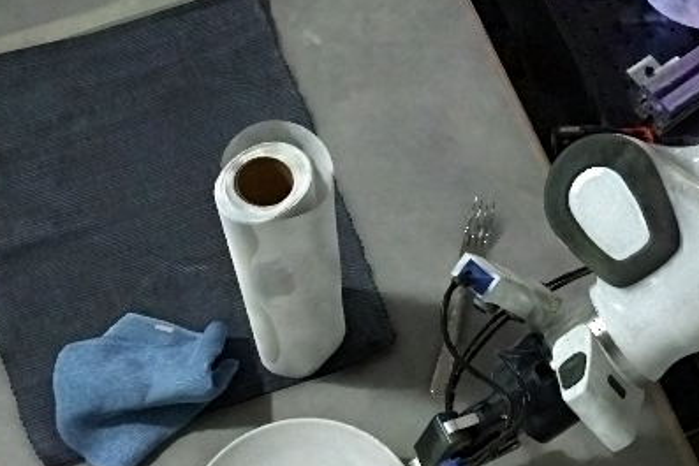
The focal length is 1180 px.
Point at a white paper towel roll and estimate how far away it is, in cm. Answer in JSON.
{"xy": [273, 236], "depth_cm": 81.2}
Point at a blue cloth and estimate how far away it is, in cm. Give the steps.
Pixel: (138, 375)
Edges: (61, 439), (190, 330)
Size in the image = sqrt((190 - 61)^2 + (439 - 330)^2) = 169 px
Actual size: about 14.4 cm
Distance = focal length * actual size / size in the image = 1180 * 14.4 / 169 = 100.5 cm
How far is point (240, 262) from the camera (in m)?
0.856
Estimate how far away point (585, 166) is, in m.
0.839
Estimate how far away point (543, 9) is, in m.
1.255
